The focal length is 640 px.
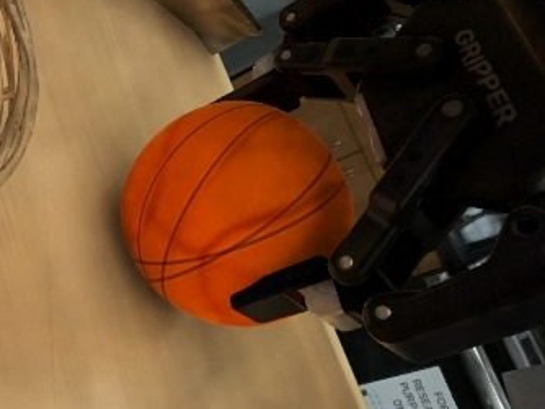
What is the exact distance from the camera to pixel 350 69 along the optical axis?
238 mm

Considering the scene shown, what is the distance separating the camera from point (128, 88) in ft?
1.018

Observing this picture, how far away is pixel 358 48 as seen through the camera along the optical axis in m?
0.235

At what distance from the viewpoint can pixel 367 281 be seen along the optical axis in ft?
0.687

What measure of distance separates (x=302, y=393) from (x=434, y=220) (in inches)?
6.28

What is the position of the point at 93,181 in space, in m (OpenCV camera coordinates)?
(-0.072, -0.009, 0.251)

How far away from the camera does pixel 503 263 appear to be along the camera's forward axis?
0.615 ft

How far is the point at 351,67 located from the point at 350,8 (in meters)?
0.039

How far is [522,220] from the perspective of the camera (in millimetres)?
193

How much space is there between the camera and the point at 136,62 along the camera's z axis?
331 millimetres

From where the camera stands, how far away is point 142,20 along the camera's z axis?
361mm

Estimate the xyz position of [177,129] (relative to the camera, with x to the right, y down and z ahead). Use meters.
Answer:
(-0.036, -0.028, 0.239)

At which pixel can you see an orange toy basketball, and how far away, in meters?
(194, 197), 0.221 meters
